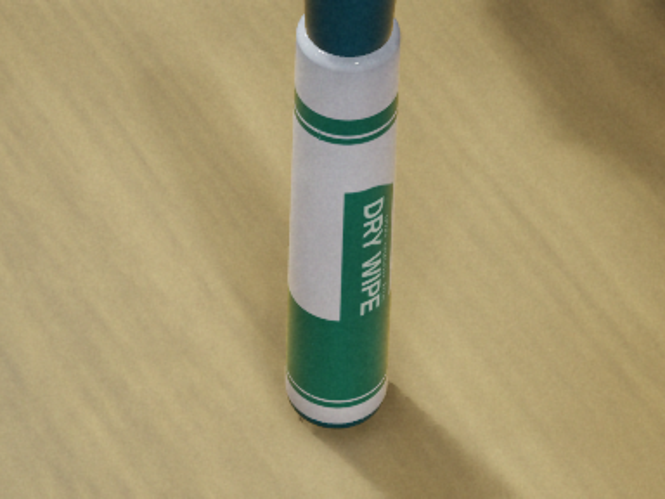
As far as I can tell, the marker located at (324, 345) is eighteen inches from the camera.
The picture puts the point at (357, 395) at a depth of nineteen inches.
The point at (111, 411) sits nineteen inches from the camera.
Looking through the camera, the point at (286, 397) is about nineteen inches away.
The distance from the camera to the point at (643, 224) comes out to twenty inches.
